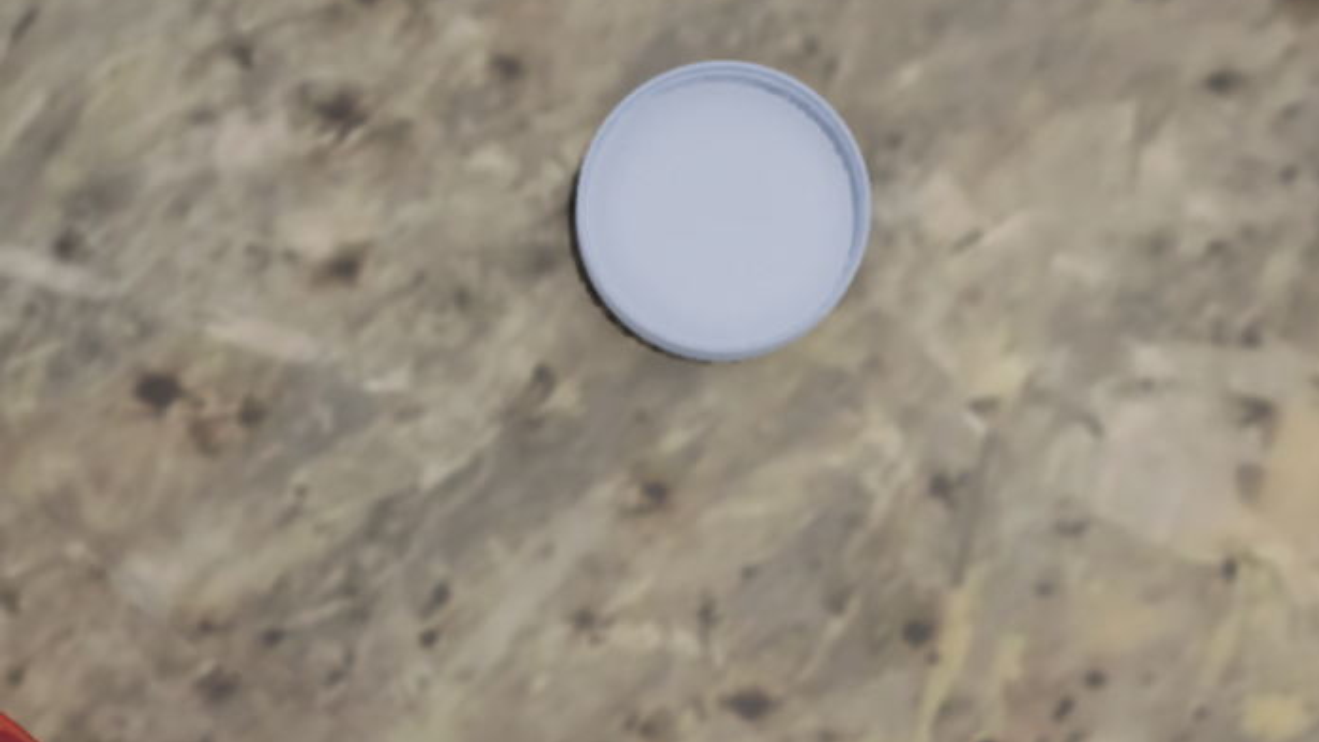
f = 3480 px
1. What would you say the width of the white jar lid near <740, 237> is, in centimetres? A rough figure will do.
7cm
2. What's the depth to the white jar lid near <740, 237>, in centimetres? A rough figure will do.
81cm
